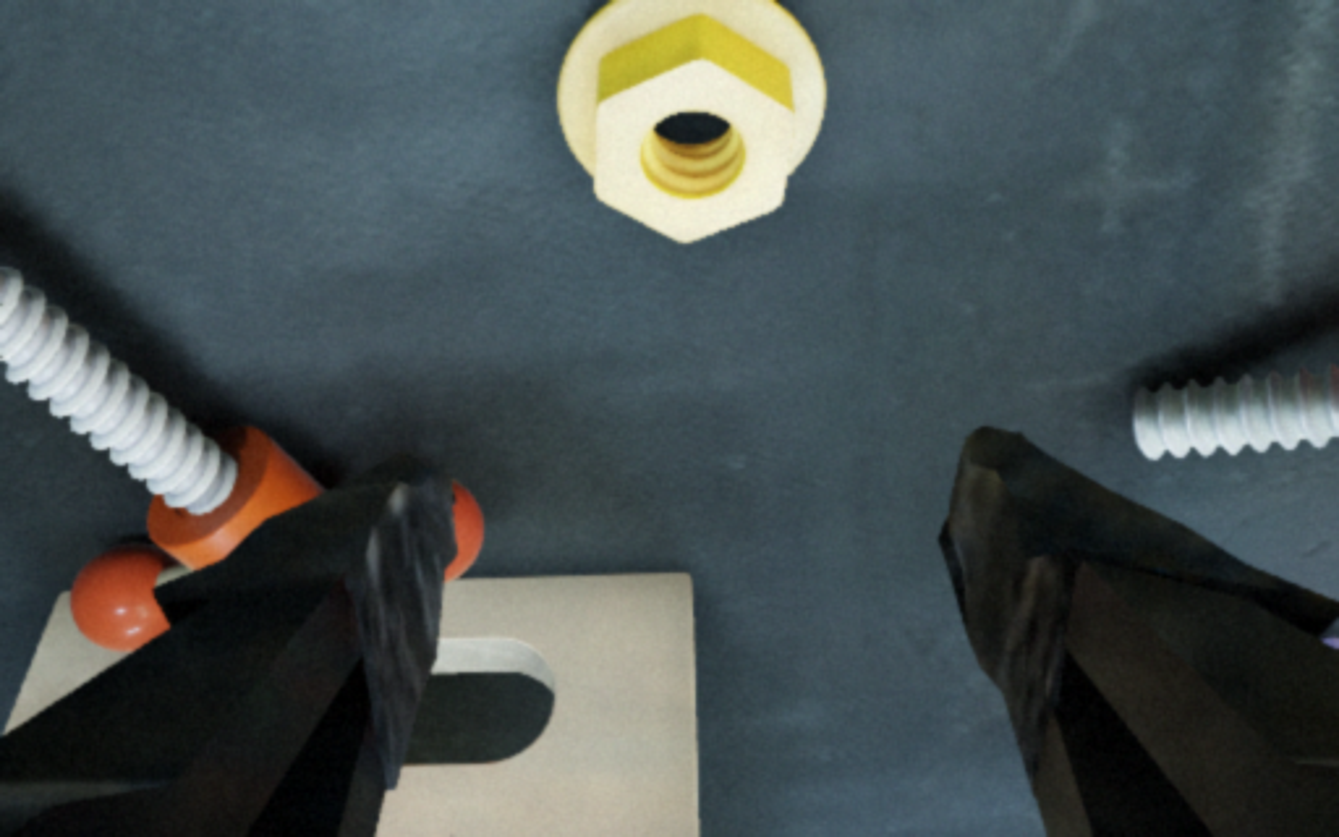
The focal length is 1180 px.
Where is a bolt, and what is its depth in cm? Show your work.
Location: (1288, 417)
Edges: (1234, 385), (1239, 449)
Span in the image = sqrt((1239 - 1234)**2 + (449 - 385)**2) = 64 px
Actual span ~ 1.0 cm
Distance from the camera = focal length * actual span / span in the image = 1180 * 1.0 / 64 = 18.4 cm
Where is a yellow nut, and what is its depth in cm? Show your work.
Location: (751, 48)
Edges: (559, 121), (820, 121)
Span in the image = 820 - 559 = 261 px
Actual span ~ 3.4 cm
Distance from the camera = focal length * actual span / span in the image = 1180 * 3.4 / 261 = 15.4 cm
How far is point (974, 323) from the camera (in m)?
0.183
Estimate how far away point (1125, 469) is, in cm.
21.0
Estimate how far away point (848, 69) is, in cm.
15.0
